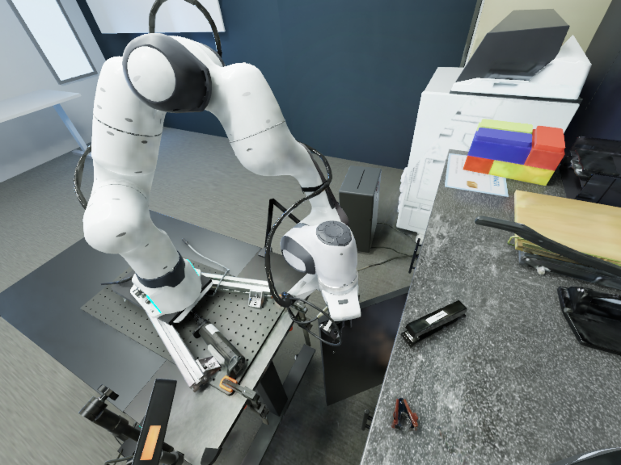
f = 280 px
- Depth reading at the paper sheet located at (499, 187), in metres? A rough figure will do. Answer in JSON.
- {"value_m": 1.06}
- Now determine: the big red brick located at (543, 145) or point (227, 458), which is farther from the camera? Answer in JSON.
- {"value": "point (227, 458)"}
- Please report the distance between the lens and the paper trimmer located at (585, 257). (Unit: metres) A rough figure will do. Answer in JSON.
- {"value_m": 0.70}
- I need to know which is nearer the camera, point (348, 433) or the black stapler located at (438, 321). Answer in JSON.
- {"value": "black stapler located at (438, 321)"}
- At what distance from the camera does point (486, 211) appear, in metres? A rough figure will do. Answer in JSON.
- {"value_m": 0.97}
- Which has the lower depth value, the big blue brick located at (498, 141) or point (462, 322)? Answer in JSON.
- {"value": "point (462, 322)"}
